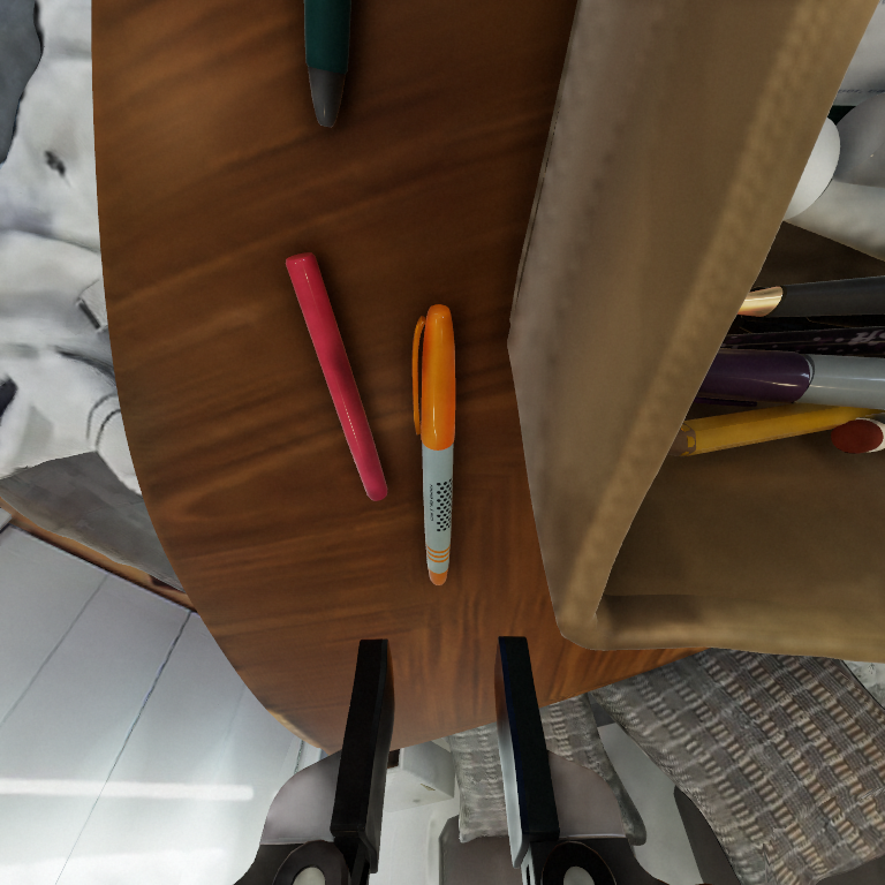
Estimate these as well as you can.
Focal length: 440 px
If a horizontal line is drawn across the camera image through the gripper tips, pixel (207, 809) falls below it.
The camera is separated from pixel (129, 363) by 15.5 cm.
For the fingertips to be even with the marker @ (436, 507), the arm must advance 7.2 cm.
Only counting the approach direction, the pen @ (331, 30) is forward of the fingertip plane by 6.6 cm.
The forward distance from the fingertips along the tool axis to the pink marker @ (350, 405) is 7.3 cm.
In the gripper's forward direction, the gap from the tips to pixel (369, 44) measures 7.6 cm.
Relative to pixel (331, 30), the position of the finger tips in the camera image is lower.
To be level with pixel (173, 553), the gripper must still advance 8.9 cm.
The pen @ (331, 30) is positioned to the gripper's left.
